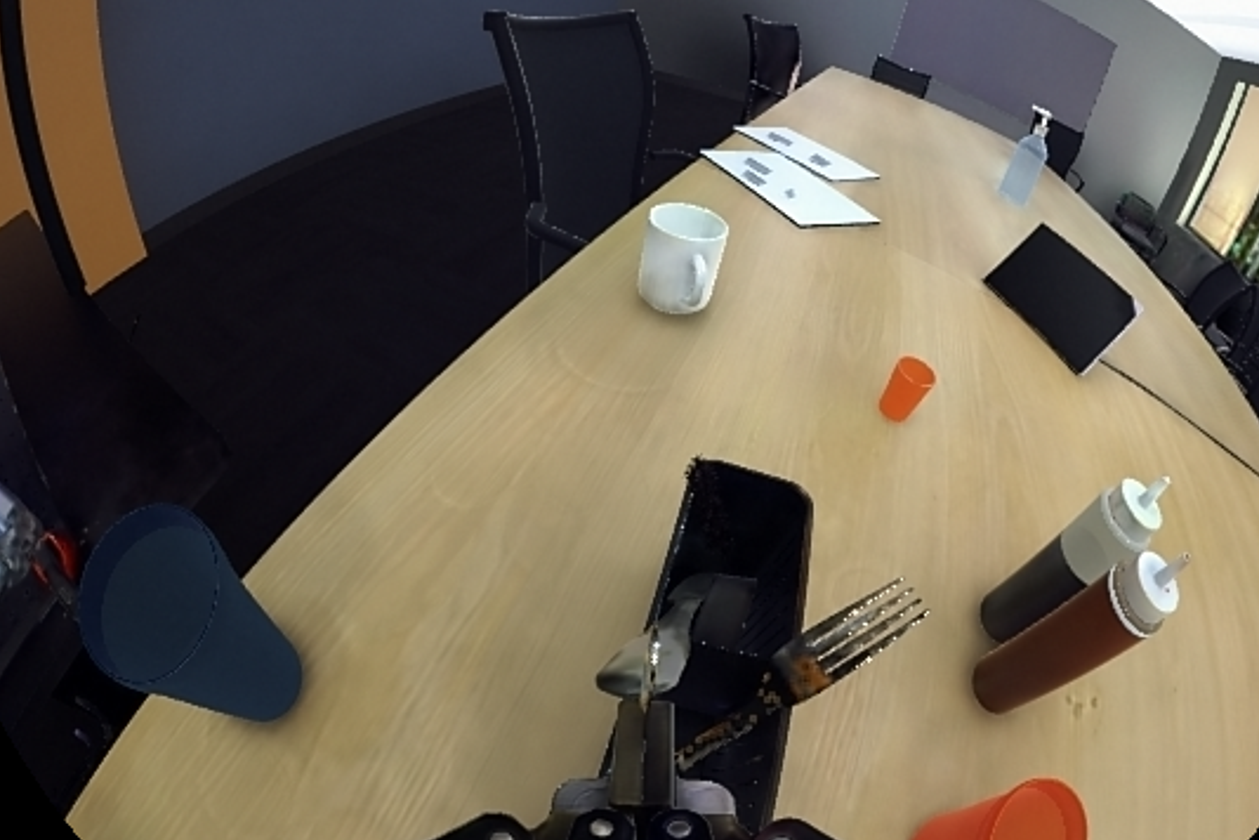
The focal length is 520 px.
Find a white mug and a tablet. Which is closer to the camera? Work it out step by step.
White mug: pixel (689, 260), depth ≈ 47.6 cm
Tablet: pixel (1071, 322), depth ≈ 63.2 cm
Depths: 47.6 < 63.2
Answer: white mug
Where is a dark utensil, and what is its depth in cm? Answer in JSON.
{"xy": [798, 661], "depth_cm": 16.5}
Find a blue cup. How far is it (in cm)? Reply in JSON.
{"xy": [149, 593], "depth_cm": 14.8}
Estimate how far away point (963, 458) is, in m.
0.437
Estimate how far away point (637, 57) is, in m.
0.964
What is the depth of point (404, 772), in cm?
18.6
